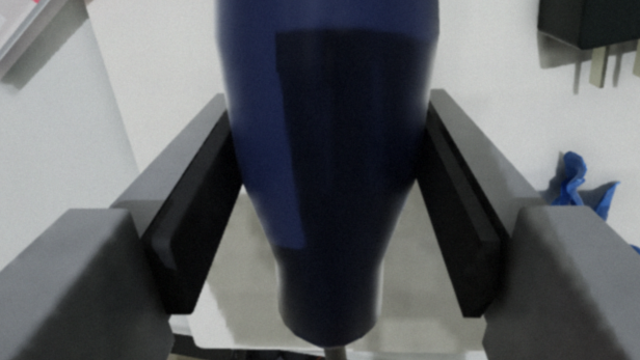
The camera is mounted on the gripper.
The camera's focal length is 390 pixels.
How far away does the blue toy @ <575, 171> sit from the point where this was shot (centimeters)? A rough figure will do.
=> 14 cm
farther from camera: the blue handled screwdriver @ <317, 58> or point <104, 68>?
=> point <104, 68>
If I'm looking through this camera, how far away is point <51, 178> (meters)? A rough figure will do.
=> 0.17 m
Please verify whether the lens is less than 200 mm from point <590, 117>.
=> yes
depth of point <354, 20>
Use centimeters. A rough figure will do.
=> 4 cm
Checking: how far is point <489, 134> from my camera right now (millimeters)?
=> 141 mm
